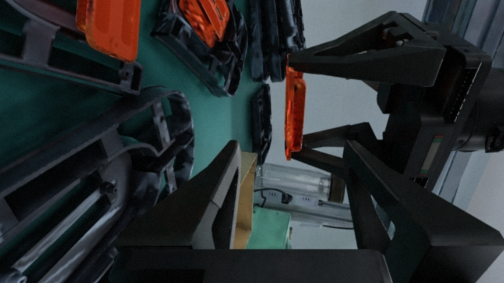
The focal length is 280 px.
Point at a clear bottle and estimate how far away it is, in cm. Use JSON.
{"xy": [306, 187], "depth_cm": 60.9}
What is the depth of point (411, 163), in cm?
17.5
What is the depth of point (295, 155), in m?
0.203
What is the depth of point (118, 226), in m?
0.182
